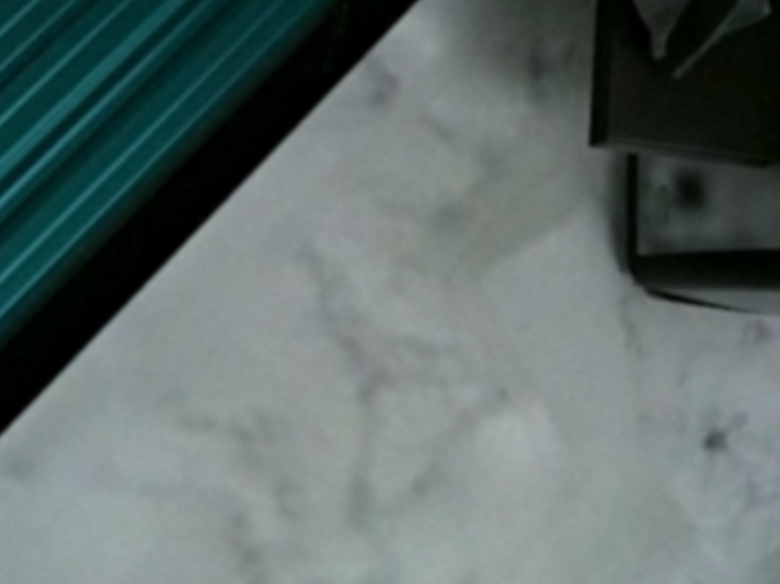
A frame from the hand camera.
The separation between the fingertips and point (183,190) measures 7.2 inches.
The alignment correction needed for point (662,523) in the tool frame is 0.6 inches right and 5.6 inches down.
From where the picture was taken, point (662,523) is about 11.5 inches away.
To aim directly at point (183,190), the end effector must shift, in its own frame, down.
